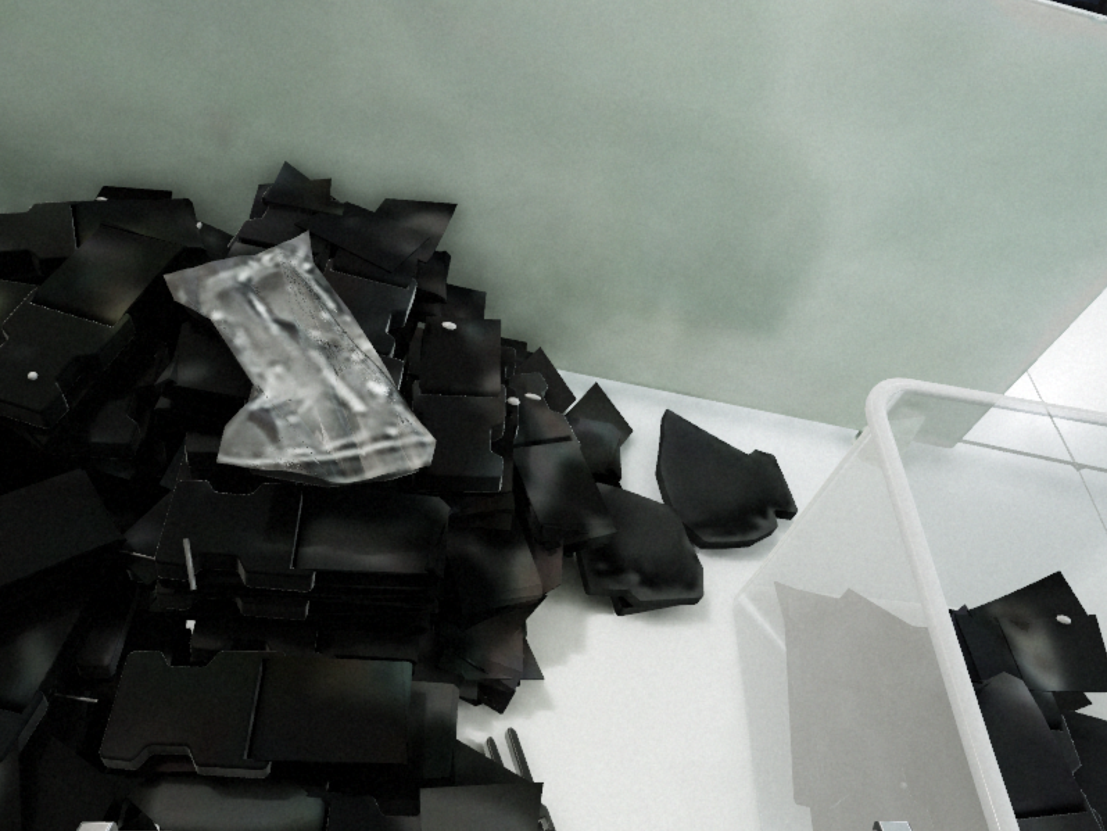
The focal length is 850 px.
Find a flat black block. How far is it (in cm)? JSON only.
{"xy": [47, 326], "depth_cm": 36.4}
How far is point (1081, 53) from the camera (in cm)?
39.8
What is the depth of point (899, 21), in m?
0.391
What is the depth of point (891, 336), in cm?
53.7
